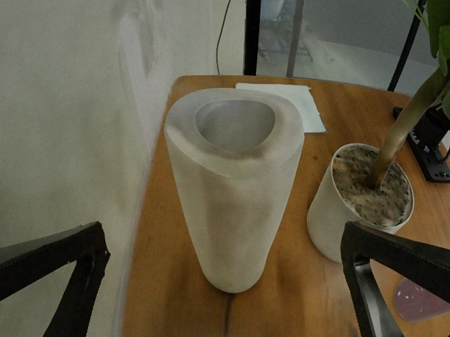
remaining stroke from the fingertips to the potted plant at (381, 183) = 0.14 meters.
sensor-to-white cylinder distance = 0.13 meters.
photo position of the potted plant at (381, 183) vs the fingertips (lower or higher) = Higher.
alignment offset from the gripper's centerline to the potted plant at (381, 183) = Right: 0.17 meters, then down: 0.04 meters.
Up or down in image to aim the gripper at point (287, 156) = Up.
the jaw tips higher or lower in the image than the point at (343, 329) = Higher.
